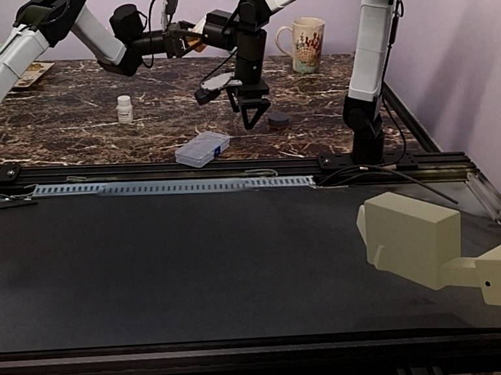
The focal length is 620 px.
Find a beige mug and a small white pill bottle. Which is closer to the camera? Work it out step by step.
Beige mug: at (312, 33), depth ~ 170.8 cm
Small white pill bottle: at (128, 114), depth ~ 144.5 cm
Compare the depths: 144.5 < 170.8
Closer: small white pill bottle
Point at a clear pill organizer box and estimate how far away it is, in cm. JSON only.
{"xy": [212, 142], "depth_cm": 131.8}
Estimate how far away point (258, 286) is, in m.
0.923
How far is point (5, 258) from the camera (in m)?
0.982
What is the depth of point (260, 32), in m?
1.229
